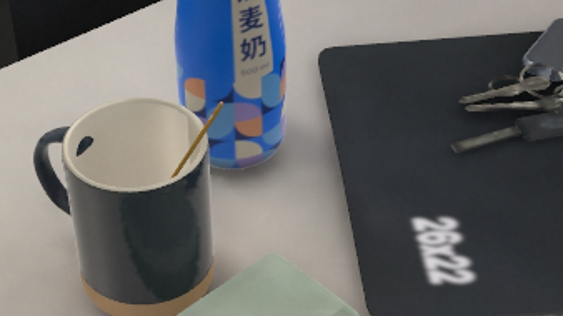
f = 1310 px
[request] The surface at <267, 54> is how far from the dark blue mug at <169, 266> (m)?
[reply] 0.149 m
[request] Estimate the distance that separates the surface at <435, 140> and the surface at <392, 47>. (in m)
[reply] 0.110 m
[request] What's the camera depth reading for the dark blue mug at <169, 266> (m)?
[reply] 0.707 m
